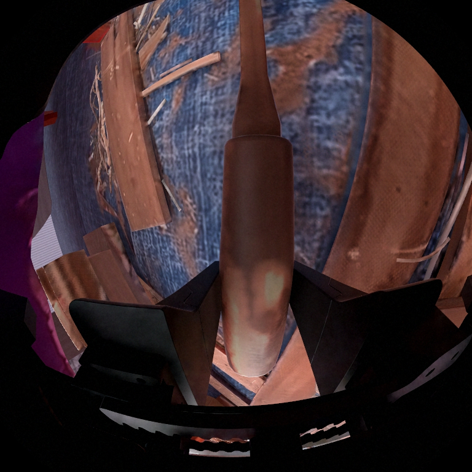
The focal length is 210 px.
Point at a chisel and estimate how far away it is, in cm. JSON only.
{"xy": [248, 289], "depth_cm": 7.7}
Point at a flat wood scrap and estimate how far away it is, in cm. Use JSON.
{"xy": [159, 35], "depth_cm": 11.7}
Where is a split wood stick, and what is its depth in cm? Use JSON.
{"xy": [189, 69], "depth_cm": 11.6}
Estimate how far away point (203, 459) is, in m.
0.013
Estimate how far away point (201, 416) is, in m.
0.026
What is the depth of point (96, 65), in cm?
17.8
